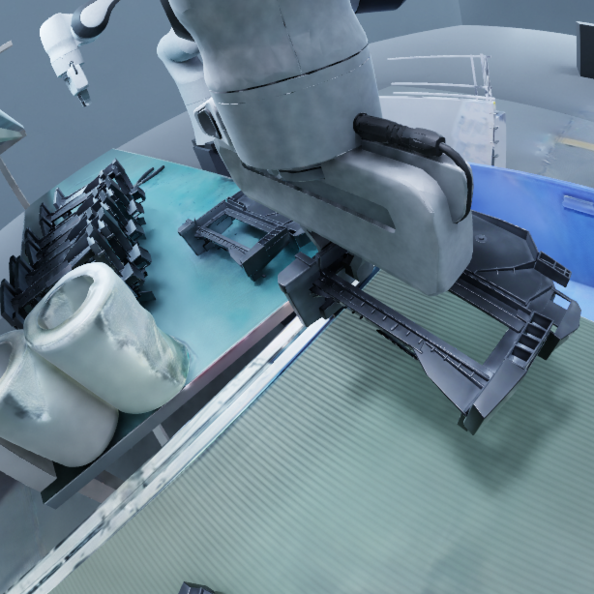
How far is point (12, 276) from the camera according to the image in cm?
39.5

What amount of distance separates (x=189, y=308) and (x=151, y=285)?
0.118 m

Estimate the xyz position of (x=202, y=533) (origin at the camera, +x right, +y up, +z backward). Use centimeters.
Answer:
(-9.0, -22.6, -28.0)

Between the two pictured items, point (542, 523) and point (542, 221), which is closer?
point (542, 523)

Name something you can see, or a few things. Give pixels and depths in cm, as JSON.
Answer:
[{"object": "white roll", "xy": [124, 341], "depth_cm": 31.0}]

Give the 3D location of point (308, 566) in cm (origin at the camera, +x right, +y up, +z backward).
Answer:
(0.9, -22.9, -24.2)

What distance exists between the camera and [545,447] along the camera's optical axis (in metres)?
0.257

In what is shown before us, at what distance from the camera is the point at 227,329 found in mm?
439

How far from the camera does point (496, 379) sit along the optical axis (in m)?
0.163

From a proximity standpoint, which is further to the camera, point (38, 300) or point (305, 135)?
point (38, 300)

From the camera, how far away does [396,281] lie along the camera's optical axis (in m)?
0.460

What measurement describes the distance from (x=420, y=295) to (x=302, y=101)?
1.121 feet

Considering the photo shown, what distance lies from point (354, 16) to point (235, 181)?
0.579 ft

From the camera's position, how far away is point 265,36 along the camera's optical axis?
118 mm

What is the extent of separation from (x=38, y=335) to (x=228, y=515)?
25.0 cm

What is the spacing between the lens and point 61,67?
0.658 m

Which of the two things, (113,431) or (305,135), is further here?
(113,431)

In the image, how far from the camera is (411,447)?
301 millimetres
